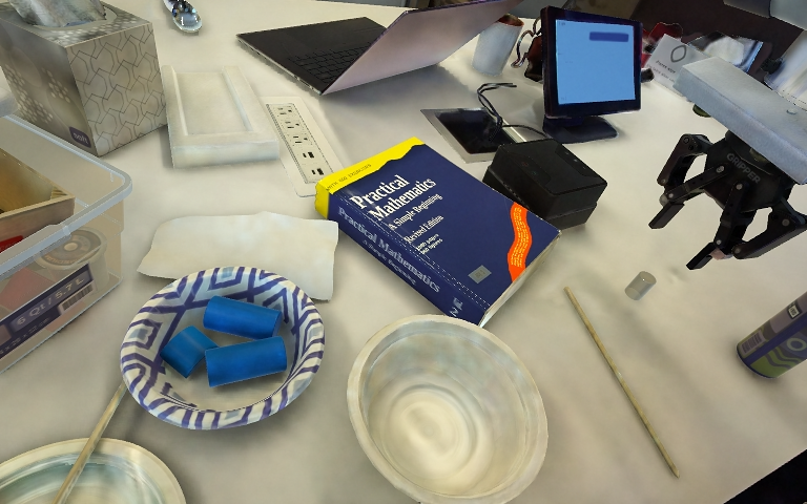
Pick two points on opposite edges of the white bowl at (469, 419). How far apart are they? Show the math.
Actual size ~ 15.2 cm
Edges: (348, 408), (544, 408)
Size in pixels = 544 - 348 = 196 px
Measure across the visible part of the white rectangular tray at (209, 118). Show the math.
Actual size ~ 12.1 cm
Edges: (167, 117), (262, 108)
Size in pixels = sqrt((262 - 167)**2 + (117 - 108)**2) = 95 px
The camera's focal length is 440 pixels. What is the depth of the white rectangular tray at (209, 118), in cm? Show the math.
Distance = focal length * actual size / size in pixels = 440 * 12.1 / 95 = 56.0 cm
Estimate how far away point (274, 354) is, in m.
0.36
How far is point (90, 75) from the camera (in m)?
0.46
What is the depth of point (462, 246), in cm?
48.5
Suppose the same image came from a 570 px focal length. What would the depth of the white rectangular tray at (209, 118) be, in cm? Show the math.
Distance = focal length * actual size / size in pixels = 570 * 12.1 / 95 = 72.6 cm
